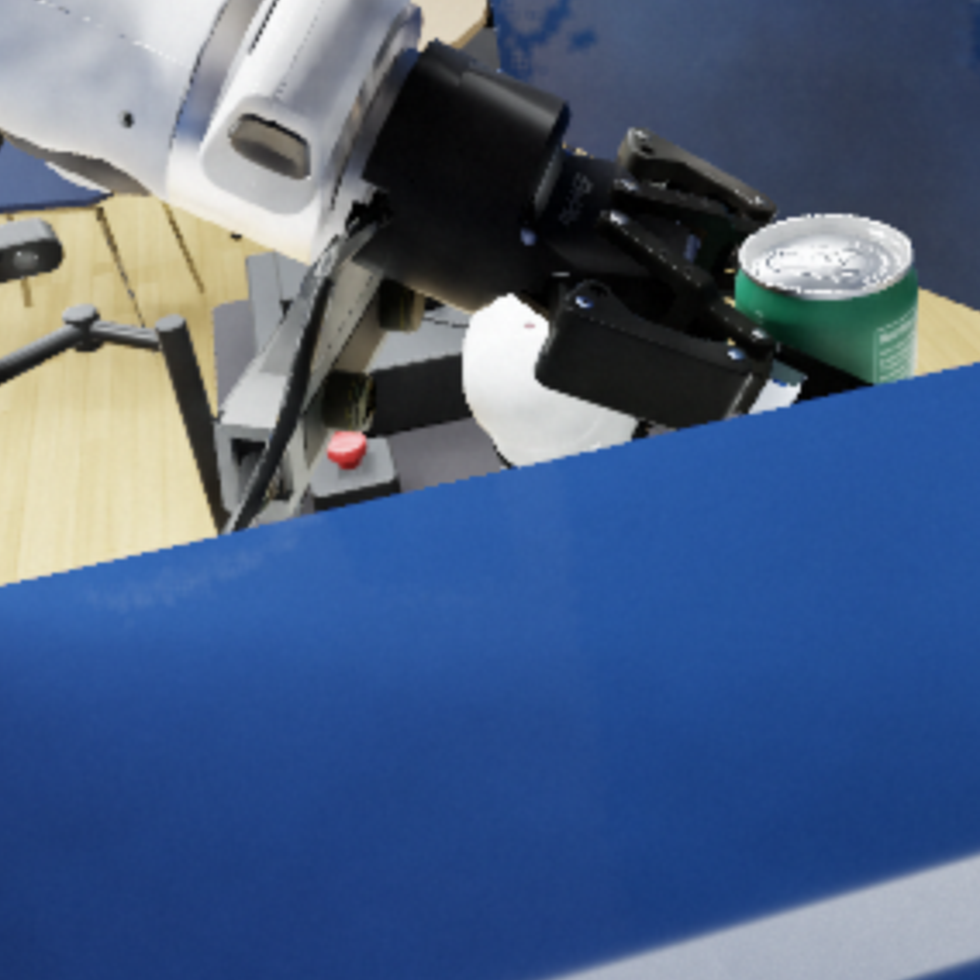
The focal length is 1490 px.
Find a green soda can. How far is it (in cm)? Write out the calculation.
Pixel: (857, 329)
Edge pixels: (735, 298), (917, 298)
Apparent span = 917 - 735 = 182 px
Real span ≈ 5.6 cm
Distance = focal length · real span / apparent span = 1490 · 5.6 / 182 = 45.8 cm
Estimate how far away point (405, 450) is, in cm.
163.7
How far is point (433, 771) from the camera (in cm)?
28.9
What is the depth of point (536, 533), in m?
0.35
